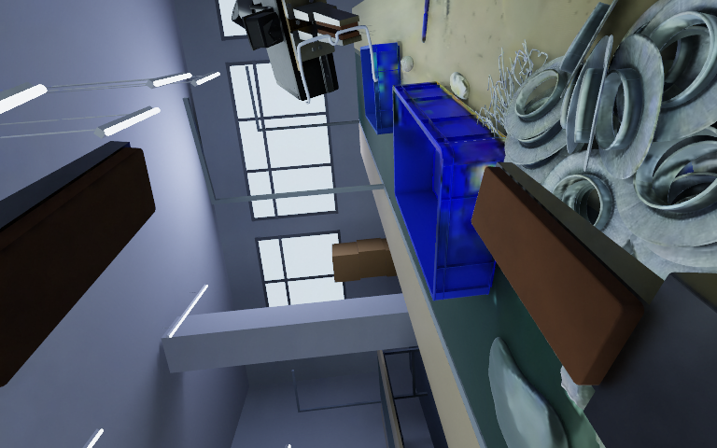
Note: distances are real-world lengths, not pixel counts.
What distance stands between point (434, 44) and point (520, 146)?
28.98 inches

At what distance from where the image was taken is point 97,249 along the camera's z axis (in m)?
0.063

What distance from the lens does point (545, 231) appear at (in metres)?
0.060

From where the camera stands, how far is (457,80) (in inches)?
35.94

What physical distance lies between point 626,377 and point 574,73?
0.418 metres

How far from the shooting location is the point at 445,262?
0.798 m

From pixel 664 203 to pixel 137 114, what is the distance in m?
1.869

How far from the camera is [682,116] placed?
0.962ft

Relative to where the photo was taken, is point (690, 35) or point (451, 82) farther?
point (451, 82)

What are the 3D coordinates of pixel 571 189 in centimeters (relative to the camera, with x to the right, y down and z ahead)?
(25.5, -4.2, 44.3)

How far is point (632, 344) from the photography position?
4.6 cm

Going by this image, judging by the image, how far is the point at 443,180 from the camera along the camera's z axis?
0.700m

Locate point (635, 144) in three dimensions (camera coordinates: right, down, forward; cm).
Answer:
(23.7, -6.8, 31.7)

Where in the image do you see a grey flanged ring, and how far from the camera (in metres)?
[627, 149], 0.331 metres

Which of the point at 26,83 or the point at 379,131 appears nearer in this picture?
the point at 26,83

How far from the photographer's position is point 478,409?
1.057 metres

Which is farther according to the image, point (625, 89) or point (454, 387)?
point (454, 387)
